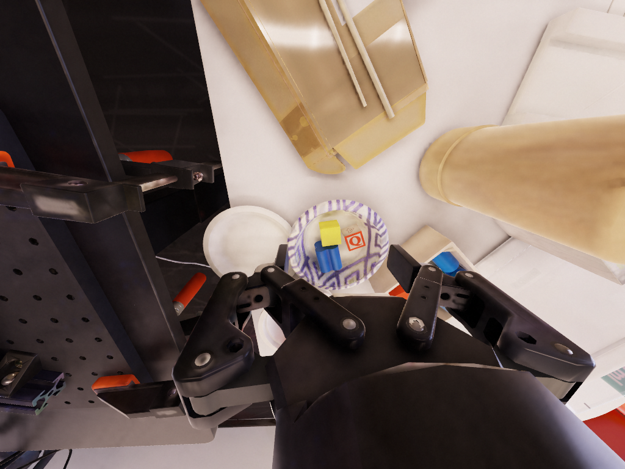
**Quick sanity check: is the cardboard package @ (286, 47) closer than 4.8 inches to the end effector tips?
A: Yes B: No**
B: No

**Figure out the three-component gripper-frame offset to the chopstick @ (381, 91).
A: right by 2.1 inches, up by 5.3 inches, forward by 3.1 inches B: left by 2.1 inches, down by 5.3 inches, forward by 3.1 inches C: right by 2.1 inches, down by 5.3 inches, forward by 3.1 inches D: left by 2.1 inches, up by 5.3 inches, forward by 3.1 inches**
A: right by 2.1 inches, up by 5.3 inches, forward by 3.1 inches

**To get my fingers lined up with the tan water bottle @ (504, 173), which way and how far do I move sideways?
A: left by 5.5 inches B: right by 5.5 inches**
B: right by 5.5 inches

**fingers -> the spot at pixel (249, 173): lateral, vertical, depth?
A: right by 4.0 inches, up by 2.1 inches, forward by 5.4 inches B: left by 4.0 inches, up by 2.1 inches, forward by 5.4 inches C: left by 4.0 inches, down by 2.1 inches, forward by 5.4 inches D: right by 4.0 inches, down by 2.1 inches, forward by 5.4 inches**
B: left by 4.0 inches, up by 2.1 inches, forward by 5.4 inches

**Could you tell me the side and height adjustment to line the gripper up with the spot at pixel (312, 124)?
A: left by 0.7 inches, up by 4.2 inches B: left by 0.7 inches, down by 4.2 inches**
A: left by 0.7 inches, up by 4.2 inches

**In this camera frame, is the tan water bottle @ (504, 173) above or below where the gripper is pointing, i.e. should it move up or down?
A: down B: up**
B: up

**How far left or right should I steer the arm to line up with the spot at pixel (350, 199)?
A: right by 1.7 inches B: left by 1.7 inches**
A: right by 1.7 inches

